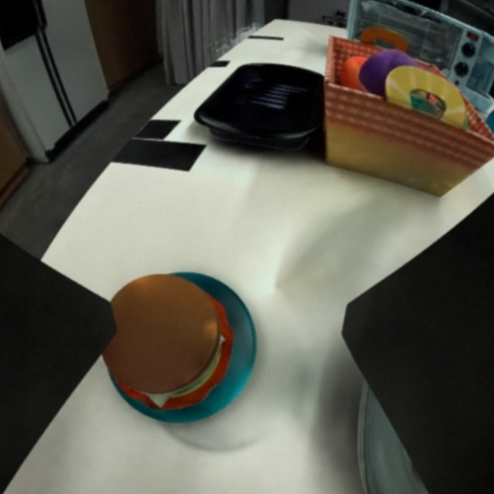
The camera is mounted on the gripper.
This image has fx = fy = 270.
Estimate the left/right move needed to align the gripper with the black tray seen at column 281, row 118. Reply in plain English. Answer: Probably 53 mm to the right.
Is the checkered basket seen at column 357, row 138 less than 100 mm away from the gripper tips or not? Yes or no? Answer: No.
Work out how far left or right pixel column 66, row 410 is from the claw. Reply in plain English. Answer: 119 mm to the left, roughly.
Identify the one nearer the gripper fingertips: pixel column 346, row 392 or the toy burger seen at column 168, row 319. Reply in plain English. Answer: The closer one is the toy burger seen at column 168, row 319.
can u tell if pixel column 130, row 309 is left or right of gripper
Reply in plain English. Answer: Left, as far as I can tell.
Does the hand have to go higher or lower in its camera image to point at the black tray seen at column 281, row 118? Reply in plain English. Answer: Up, in its own frame.
Looking through the wrist camera, do I go up or down to face pixel column 66, row 410 head-on? Reply in plain English. Answer: Move the hand down.
